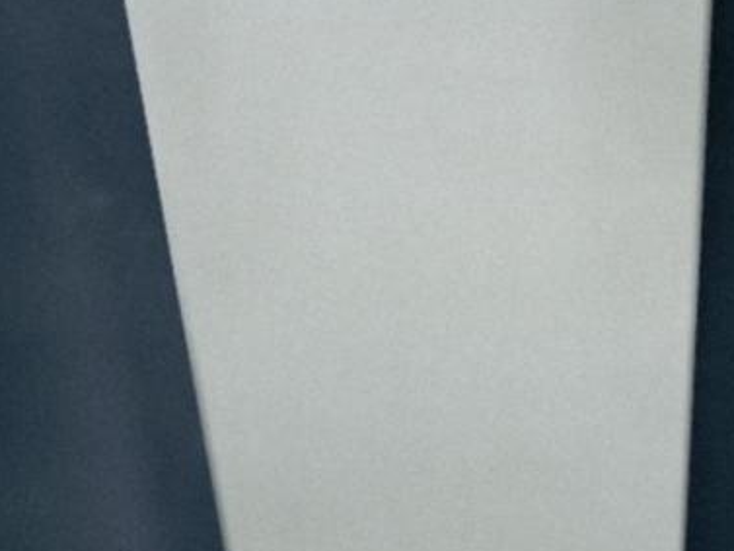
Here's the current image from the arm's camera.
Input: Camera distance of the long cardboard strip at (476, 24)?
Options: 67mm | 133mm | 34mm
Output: 133mm
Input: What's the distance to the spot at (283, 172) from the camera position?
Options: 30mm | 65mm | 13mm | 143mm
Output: 143mm
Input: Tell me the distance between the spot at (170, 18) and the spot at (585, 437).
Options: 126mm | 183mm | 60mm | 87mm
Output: 60mm
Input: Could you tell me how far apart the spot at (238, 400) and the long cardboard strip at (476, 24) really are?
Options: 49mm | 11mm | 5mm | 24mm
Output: 49mm
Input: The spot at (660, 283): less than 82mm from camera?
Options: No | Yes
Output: No
